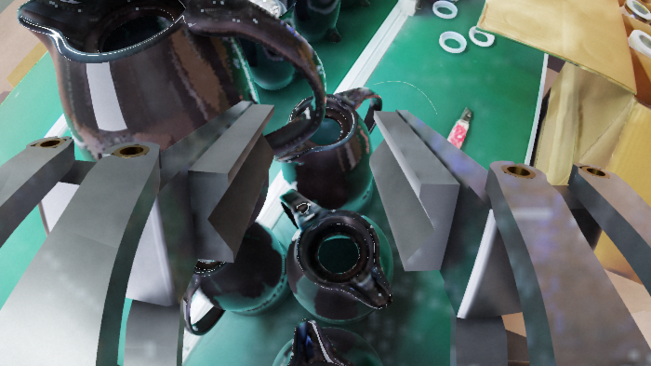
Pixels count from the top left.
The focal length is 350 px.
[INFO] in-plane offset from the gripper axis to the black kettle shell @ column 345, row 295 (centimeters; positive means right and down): (1.9, 18.6)
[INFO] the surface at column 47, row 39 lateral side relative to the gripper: left
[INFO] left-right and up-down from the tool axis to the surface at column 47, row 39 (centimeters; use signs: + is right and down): (-12.9, -4.2)
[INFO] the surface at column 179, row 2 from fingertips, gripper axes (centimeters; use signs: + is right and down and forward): (-7.5, -5.5, 6.1)
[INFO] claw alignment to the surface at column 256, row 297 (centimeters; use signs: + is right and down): (-7.6, 24.0)
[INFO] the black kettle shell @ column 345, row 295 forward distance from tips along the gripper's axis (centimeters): 12.5
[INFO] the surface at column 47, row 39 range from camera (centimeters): 12.4
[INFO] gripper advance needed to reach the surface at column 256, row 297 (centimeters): 17.9
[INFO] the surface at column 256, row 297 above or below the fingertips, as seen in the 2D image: below
